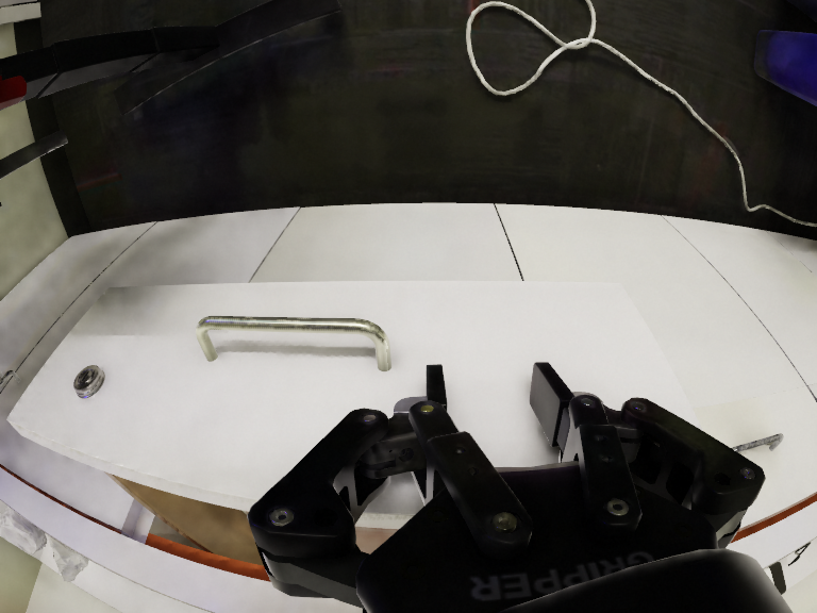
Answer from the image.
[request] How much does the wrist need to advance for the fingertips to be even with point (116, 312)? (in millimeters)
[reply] 64
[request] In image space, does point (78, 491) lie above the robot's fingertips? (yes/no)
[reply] No.
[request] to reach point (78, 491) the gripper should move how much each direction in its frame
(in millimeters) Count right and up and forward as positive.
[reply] (-401, -189, +37)
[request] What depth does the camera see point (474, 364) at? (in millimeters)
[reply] 186
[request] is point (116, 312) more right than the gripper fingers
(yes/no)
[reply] No.
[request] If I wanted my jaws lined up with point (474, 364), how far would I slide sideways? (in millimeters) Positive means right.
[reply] -3
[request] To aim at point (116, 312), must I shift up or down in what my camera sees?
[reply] up
